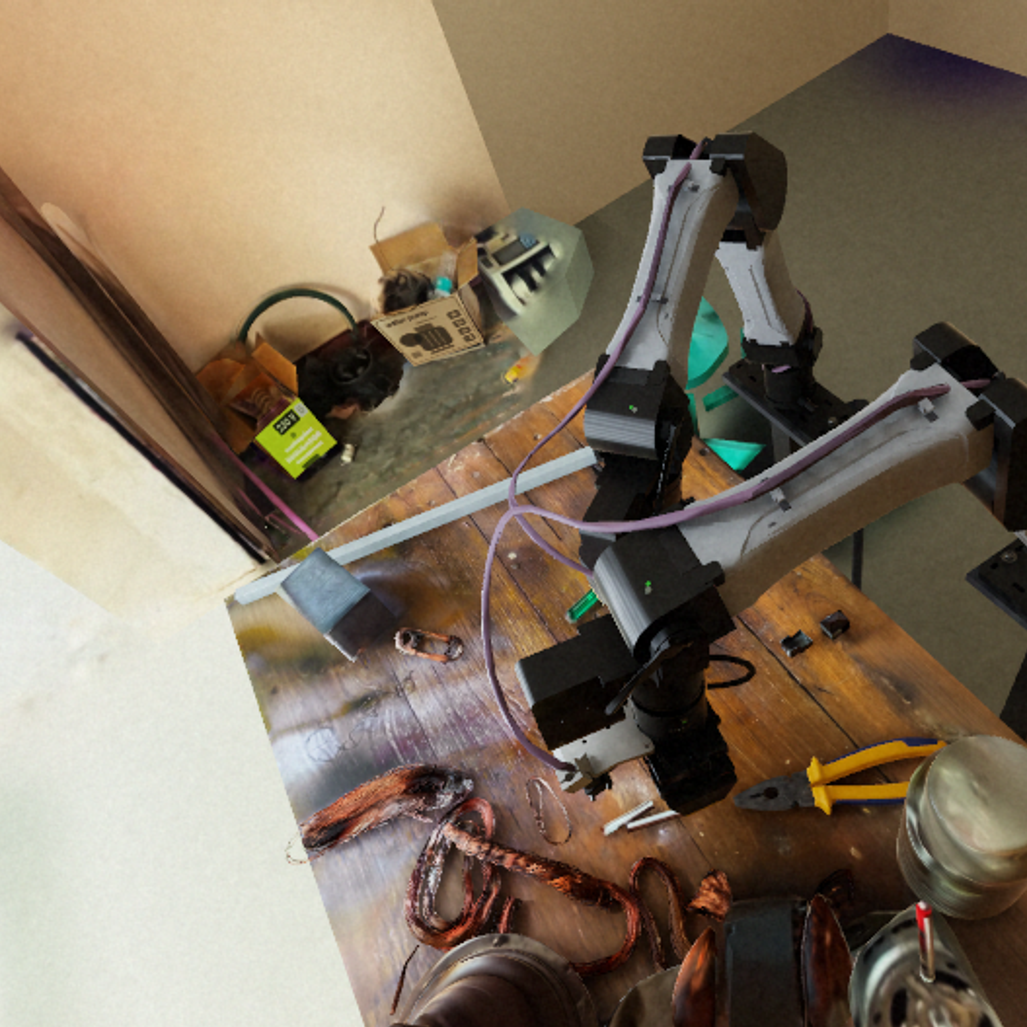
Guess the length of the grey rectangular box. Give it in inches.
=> 5.8
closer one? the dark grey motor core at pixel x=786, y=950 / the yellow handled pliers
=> dark grey motor core
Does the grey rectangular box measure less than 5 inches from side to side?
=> yes
